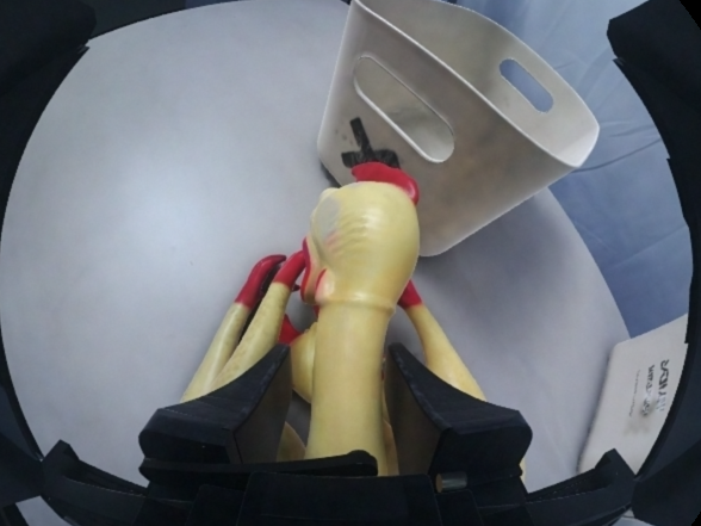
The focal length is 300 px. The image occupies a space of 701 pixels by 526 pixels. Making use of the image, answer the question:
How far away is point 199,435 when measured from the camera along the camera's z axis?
0.153ft

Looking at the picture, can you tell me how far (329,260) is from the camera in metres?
0.116

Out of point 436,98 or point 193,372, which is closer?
point 436,98

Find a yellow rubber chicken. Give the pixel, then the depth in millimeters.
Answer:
[373, 222], 109 millimeters

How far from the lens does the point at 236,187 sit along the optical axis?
0.219 m

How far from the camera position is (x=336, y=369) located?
0.097m

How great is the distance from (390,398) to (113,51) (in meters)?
0.495

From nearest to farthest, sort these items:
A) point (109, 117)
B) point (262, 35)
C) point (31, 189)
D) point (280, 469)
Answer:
point (280, 469) < point (31, 189) < point (109, 117) < point (262, 35)

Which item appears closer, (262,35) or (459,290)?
(459,290)

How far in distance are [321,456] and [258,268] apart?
12.2cm

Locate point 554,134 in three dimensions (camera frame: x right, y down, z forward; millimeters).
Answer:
(227, -143, 257)

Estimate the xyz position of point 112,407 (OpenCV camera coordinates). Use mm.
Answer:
(-150, 91, 131)

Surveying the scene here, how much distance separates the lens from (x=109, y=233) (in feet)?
0.564

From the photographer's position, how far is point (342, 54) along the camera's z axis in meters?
0.156

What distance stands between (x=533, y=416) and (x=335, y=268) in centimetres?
25.5

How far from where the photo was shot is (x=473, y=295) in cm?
25.0

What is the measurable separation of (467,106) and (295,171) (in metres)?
0.161

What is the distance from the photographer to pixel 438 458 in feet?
0.177
